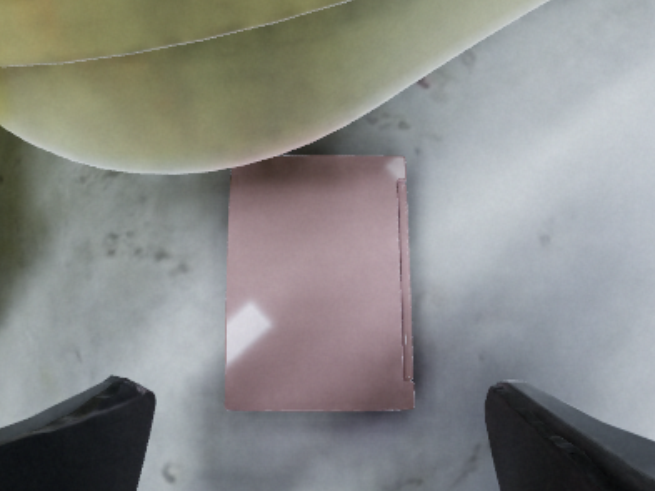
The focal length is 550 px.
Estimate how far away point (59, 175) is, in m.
0.170
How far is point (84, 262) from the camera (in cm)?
16.3
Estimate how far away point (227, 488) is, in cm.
14.6
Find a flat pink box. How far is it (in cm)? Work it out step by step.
Position in the image: (347, 275)
Edges: (320, 154), (320, 410)
Span in the image = 410 - 154 = 256 px
Actual span ~ 7.3 cm
Depth = focal length * actual span / span in the image = 550 * 7.3 / 256 = 15.7 cm
